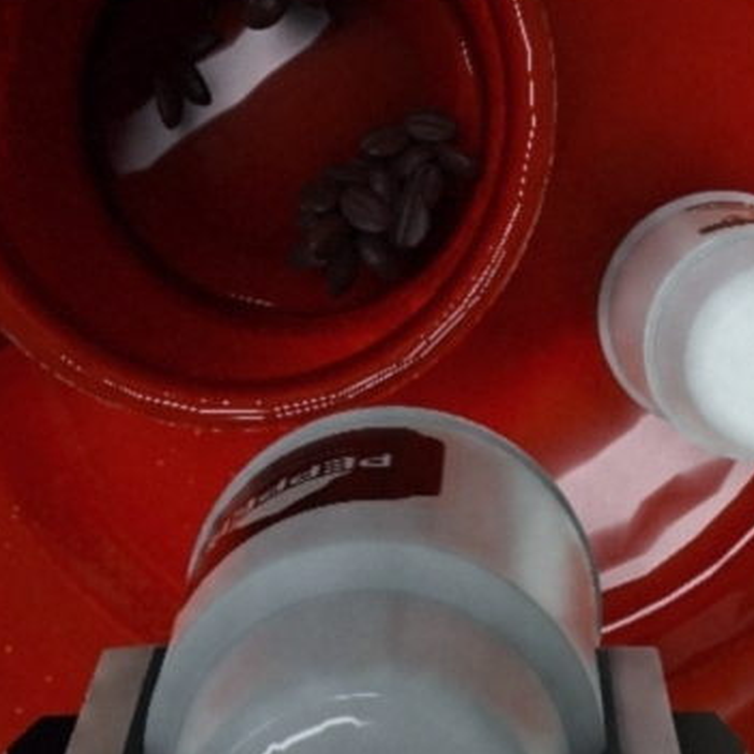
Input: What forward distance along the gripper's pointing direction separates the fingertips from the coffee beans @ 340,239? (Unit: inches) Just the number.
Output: 5.4
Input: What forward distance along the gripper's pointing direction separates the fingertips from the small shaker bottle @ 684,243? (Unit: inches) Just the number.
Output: 4.9
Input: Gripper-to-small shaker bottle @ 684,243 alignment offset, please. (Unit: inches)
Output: right: 1.8; up: 0.3
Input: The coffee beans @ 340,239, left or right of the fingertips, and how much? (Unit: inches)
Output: left: 0.5
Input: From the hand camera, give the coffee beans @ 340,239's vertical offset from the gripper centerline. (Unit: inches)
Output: up: 0.2
